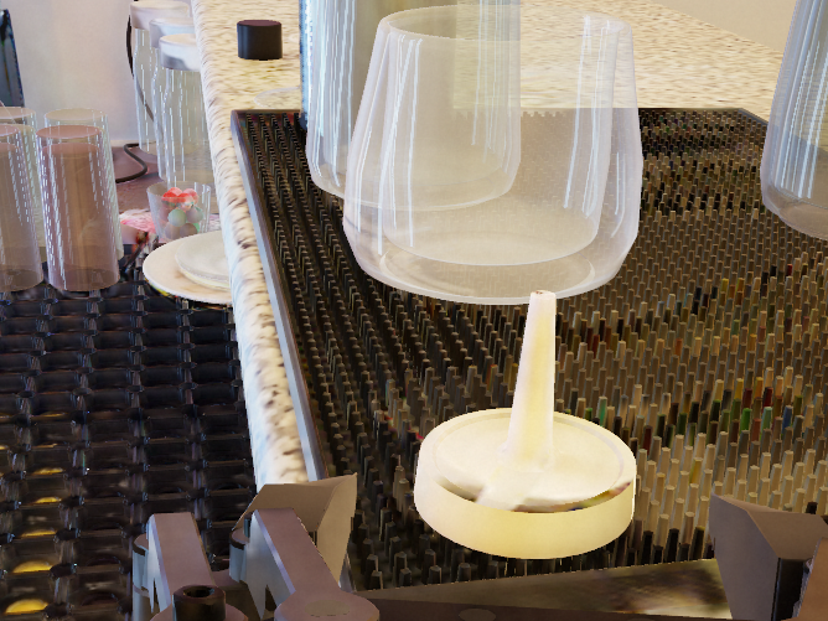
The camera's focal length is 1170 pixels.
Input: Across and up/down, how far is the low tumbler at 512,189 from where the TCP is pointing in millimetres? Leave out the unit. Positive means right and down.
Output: (-2, -54)
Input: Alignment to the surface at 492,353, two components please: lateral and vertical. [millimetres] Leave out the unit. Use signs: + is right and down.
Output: (-8, -3)
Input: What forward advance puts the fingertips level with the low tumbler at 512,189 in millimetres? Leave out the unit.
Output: 138
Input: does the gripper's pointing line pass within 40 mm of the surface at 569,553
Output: yes
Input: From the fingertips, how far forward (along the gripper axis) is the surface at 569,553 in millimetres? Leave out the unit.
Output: 16
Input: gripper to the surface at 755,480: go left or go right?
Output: right
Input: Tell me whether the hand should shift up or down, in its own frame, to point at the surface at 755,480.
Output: down
